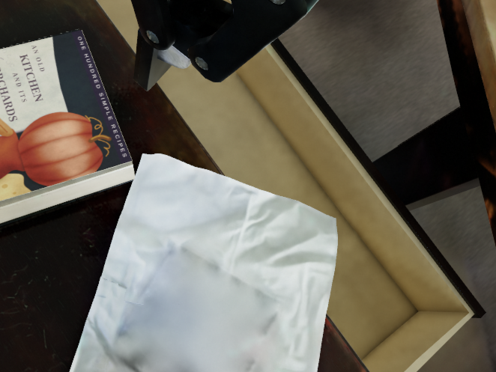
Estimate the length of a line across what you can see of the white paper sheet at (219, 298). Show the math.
Actual size ≈ 20.9 cm
Edge pixels: (105, 262), (322, 332)
Size in the image = √((322 − 105)² + (332 − 262)²) = 228 px
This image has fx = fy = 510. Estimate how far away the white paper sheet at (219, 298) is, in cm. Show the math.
Distance from the camera = focal length × actual size / size in the image = 510 × 20.9 / 228 = 46.8 cm
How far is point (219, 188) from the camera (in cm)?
48.6
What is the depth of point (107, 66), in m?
0.494
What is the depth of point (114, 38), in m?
0.502
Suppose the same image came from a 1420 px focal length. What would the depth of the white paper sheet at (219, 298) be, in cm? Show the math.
Distance from the camera = focal length × actual size / size in the image = 1420 × 20.9 / 228 = 130.2 cm
